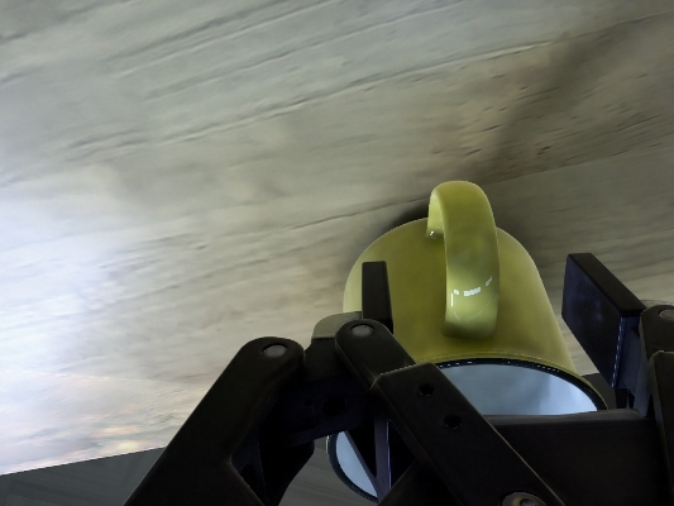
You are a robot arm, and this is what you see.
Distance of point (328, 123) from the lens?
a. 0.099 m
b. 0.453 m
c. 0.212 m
c.
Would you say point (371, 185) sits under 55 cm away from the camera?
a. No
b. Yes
b.
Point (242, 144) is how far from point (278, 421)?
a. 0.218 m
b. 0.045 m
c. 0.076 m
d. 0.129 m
d.
